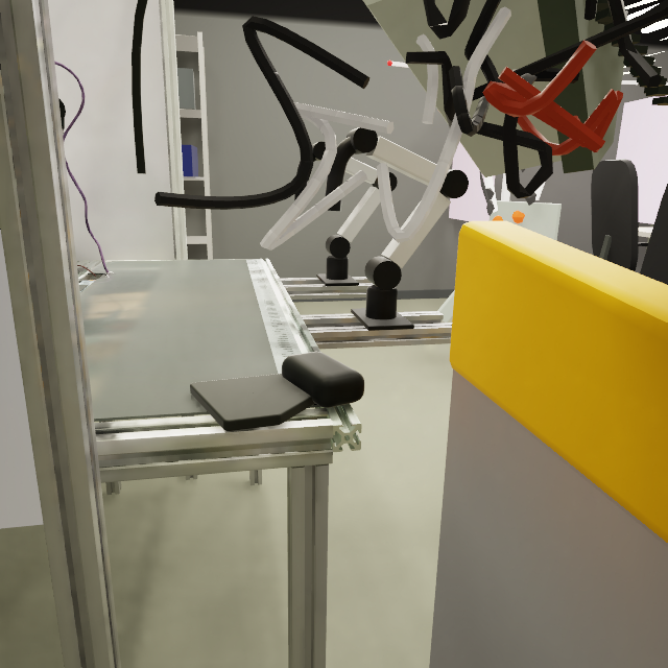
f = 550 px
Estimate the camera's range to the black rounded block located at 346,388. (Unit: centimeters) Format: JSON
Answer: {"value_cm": 57.9}
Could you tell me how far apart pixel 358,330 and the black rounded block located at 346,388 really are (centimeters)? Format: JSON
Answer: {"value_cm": 33.6}
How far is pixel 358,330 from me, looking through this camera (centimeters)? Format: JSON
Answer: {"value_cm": 90.8}
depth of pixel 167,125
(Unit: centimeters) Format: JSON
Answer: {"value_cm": 157.5}
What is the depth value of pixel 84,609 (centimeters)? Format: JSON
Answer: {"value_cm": 50.0}
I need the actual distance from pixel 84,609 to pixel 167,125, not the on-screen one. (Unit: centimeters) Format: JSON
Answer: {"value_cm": 139.1}
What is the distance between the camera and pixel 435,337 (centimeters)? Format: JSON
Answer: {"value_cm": 94.5}
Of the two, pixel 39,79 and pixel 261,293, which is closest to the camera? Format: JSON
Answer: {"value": "pixel 39,79"}
